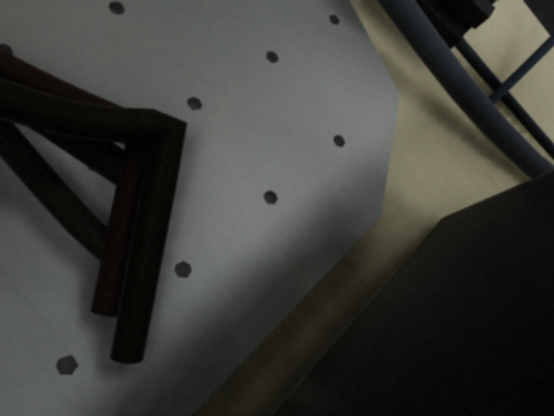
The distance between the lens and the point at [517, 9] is 294 millimetres.
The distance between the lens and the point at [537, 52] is 244 millimetres.
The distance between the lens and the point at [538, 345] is 92 millimetres.
